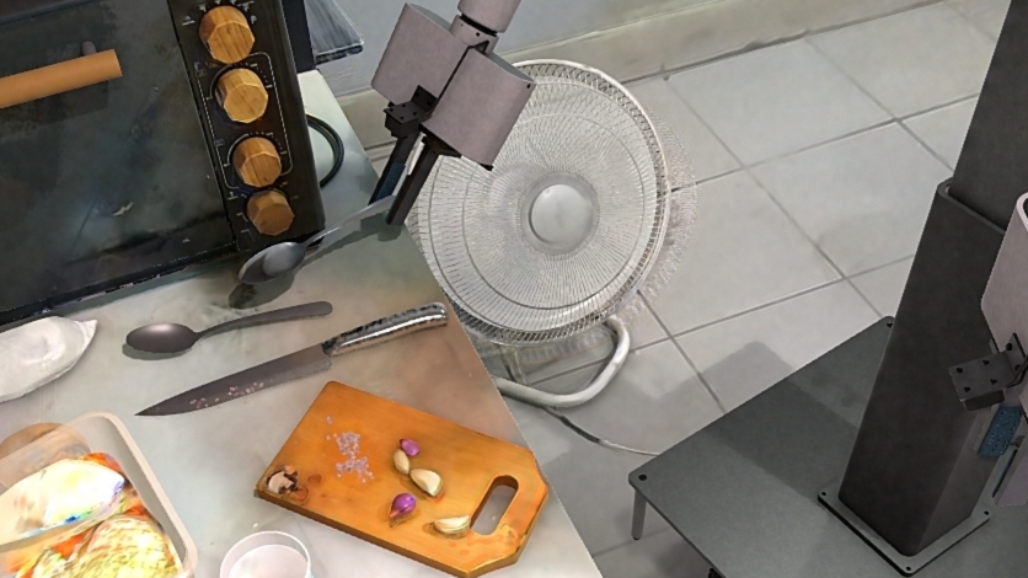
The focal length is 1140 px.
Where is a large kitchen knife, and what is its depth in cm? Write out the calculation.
Position in the image: (177, 406)
Edge pixels: (160, 415), (446, 309)
Apparent size = sqrt((446 - 160)^2 + (415 - 309)^2) = 305 px
Real size: about 28.7 cm
Distance from the camera = focal length * real size / apparent size = 1140 * 28.7 / 305 = 107.3 cm
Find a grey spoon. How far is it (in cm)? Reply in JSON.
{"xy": [289, 253], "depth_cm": 111.8}
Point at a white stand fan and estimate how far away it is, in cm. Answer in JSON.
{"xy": [562, 240], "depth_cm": 197.2}
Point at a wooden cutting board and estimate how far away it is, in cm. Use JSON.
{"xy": [470, 554], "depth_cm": 92.0}
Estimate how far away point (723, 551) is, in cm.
164.7
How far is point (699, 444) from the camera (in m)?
1.776
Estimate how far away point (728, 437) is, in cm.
178.1
